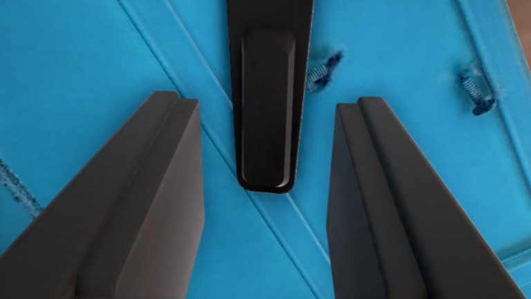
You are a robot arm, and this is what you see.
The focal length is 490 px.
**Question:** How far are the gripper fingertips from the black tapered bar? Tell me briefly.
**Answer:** My estimate: 1.7 centimetres.

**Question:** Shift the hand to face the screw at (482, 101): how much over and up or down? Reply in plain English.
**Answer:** 3.7 centimetres to the right and 0.7 centimetres up in the tool frame.

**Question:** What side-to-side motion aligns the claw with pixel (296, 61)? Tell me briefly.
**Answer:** Roughly 0.5 centimetres to the right.

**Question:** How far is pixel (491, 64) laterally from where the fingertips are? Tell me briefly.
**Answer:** From here, 3.8 centimetres to the right.

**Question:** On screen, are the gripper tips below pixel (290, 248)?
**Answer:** No.

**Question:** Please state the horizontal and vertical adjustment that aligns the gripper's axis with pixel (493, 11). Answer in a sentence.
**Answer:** The gripper should go 3.6 centimetres to the right and 2.1 centimetres up.

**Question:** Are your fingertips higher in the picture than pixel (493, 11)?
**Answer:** No.

